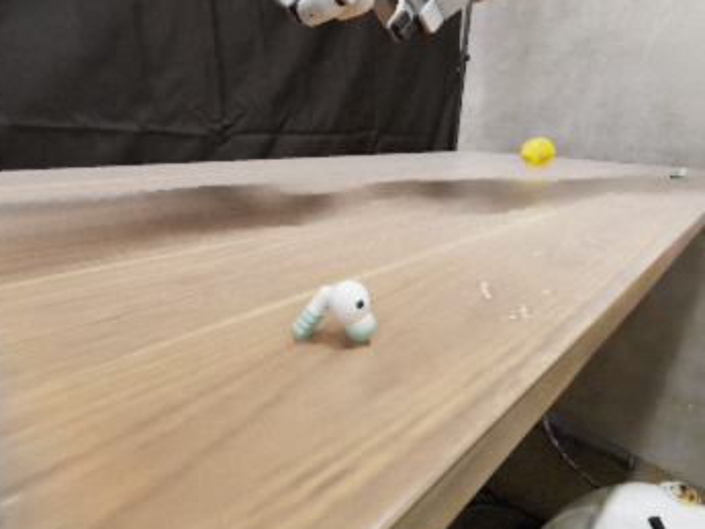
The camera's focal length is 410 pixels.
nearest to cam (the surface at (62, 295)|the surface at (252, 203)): surface at (62, 295)
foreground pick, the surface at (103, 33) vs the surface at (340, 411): surface at (340, 411)
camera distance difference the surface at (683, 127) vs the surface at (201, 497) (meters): 0.817
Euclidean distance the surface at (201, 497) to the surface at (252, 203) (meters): 0.354
